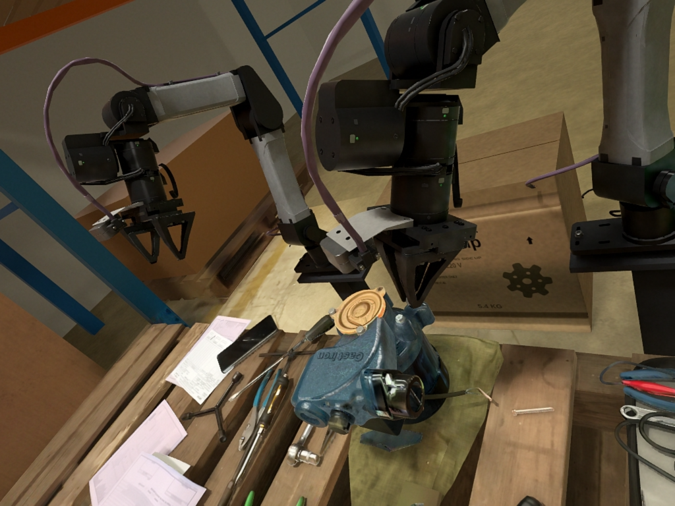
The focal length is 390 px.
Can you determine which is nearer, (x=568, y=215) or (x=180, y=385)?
(x=568, y=215)

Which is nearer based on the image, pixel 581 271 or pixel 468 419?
pixel 468 419

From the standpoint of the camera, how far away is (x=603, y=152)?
49.4 centimetres

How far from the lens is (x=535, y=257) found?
76.9cm

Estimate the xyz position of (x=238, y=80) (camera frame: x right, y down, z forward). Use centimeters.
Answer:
(-18.8, -32.9, 73.7)

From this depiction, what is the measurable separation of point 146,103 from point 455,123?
525 mm

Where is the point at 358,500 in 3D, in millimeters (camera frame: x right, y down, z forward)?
(29, 336, 525)

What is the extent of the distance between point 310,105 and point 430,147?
0.475ft

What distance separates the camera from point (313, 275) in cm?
99.2

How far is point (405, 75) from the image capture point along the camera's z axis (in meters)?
0.352

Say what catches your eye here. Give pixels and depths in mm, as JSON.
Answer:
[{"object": "ratchet wrench", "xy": [304, 455], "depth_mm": 598}, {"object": "black smartphone", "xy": [254, 340], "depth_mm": 919}, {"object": "blue pump", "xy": [412, 383], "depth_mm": 401}, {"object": "tan cover plate", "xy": [366, 300], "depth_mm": 529}, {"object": "cable", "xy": [627, 421], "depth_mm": 418}]

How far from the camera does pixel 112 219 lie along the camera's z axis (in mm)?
593

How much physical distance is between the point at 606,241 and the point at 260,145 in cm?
63.5

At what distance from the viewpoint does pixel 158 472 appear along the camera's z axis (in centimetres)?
69.4

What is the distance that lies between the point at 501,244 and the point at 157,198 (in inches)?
25.69

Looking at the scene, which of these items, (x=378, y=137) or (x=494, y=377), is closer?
(x=378, y=137)

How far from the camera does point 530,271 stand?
31.39 inches

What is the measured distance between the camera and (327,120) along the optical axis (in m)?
0.316
